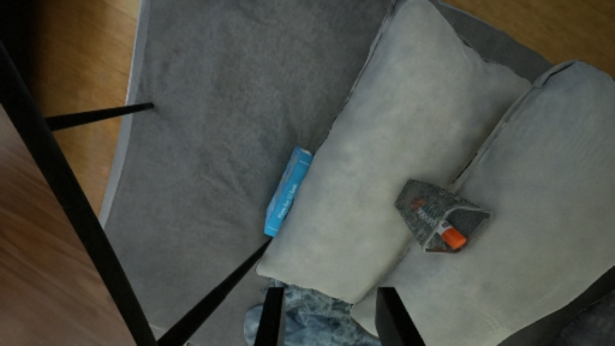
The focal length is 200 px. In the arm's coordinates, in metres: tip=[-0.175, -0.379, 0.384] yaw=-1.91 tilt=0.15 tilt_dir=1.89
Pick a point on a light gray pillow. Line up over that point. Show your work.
Light gray pillow: pixel (430, 133)
Where the gripper would land: (333, 142)
Gap right in the image ≈ 0.176 m
Gap up in the image ≈ 0.027 m
Image right, in the arm's axes = (cos(yaw), sin(yaw)) = (cos(-1.91), sin(-1.91)) = (-0.333, -0.943)
Image up, in the arm's axes = (-sin(yaw), cos(yaw)) = (0.943, -0.333)
Move = gap right × image right + gap up × image up = 0.176 × (-0.333, -0.943) + 0.027 × (0.943, -0.333) = (-0.033, -0.175) m
Goal = tip + move = (-0.175, -0.379) + (-0.033, -0.175) = (-0.208, -0.554) m
Distance to move = √((-0.033)² + (-0.175)²) = 0.178 m
Lined up already (within 0.02 m)? 0.178 ≥ 0.02, so no
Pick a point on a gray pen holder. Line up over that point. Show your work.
Gray pen holder: pixel (451, 208)
Where the gripper would land: (333, 142)
Gap right in the image ≈ 0.177 m
Gap up in the image ≈ -0.066 m
Image right, in the arm's axes = (cos(yaw), sin(yaw)) = (cos(-1.91), sin(-1.91)) = (-0.333, -0.943)
Image up, in the arm's axes = (-sin(yaw), cos(yaw)) = (0.943, -0.333)
Move = gap right × image right + gap up × image up = 0.177 × (-0.333, -0.943) + (-0.066) × (0.943, -0.333) = (-0.121, -0.145) m
Goal = tip + move = (-0.175, -0.379) + (-0.121, -0.145) = (-0.296, -0.524) m
Distance to move = √((-0.121)² + (-0.145)²) = 0.189 m
Lined up already (within 0.02 m)? 0.189 ≥ 0.02, so no
